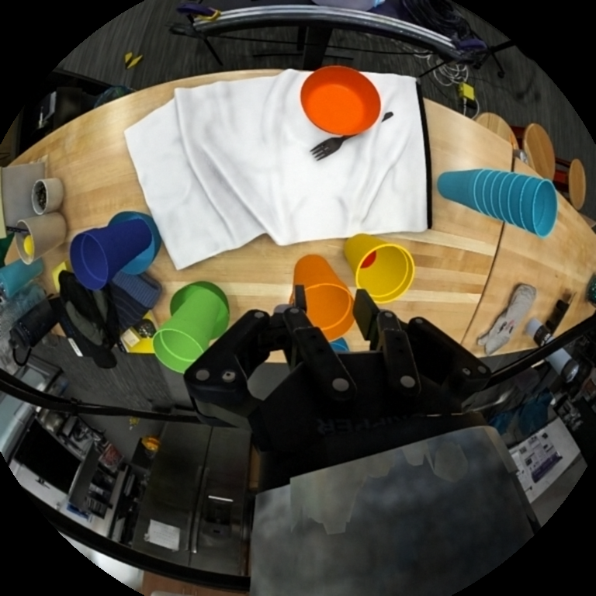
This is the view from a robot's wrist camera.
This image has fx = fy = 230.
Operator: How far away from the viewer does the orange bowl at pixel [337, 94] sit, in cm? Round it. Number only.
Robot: 26
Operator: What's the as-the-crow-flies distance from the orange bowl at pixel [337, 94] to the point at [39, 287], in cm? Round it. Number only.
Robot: 88
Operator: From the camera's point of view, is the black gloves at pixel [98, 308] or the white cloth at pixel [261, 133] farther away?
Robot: black gloves
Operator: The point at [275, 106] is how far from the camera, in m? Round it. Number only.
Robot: 0.27
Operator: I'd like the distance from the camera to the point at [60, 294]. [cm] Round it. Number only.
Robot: 32
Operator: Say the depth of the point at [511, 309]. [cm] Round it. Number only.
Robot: 48
